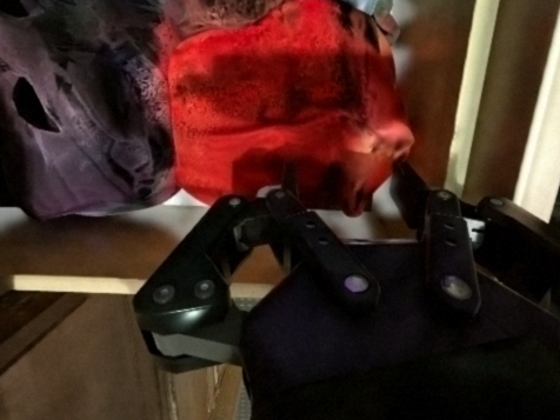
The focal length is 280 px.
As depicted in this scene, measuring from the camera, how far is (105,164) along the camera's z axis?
0.202 m

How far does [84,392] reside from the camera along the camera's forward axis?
353 mm

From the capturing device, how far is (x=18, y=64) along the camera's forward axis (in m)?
0.164

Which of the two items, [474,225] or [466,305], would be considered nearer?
[466,305]

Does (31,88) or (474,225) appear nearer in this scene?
(474,225)

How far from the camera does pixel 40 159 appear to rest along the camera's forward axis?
0.206 metres

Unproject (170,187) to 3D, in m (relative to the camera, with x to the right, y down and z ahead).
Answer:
(-0.095, -0.022, 0.249)

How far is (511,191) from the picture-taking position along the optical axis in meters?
0.122

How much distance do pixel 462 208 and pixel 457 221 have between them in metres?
0.030

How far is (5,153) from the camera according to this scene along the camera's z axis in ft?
0.656

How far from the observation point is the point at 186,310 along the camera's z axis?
0.241ft

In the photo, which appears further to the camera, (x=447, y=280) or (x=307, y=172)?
(x=307, y=172)

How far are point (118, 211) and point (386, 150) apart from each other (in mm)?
234

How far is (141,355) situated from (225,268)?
46.5 centimetres

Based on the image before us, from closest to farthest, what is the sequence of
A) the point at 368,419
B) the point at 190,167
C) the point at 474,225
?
the point at 368,419, the point at 474,225, the point at 190,167

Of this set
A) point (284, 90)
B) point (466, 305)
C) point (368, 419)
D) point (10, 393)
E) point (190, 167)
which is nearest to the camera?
point (368, 419)

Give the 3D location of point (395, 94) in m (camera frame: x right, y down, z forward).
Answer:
(0.087, -0.087, 0.194)

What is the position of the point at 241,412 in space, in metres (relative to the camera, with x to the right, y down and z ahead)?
(-0.150, 0.823, 1.251)

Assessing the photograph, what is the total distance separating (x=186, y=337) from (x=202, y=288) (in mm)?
13

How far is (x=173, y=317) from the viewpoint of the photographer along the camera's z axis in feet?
0.241

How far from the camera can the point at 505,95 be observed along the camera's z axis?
0.403 feet

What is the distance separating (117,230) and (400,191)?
24.7 centimetres
